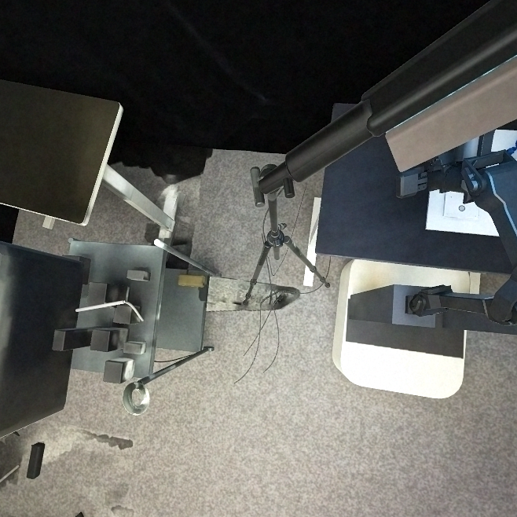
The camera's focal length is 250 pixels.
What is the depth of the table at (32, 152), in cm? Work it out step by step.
Real size ≈ 56.3 cm
Endpoints: (22, 209), (45, 88)
Apparent size = √((45 − 22)² + (209 − 88)²) = 123 px
Depth = focal length × real size ÷ apparent size = 250 × 56.3 ÷ 123 = 114.4 cm
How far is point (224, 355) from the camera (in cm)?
179.7
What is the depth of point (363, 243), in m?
0.906
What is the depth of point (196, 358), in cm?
181.8
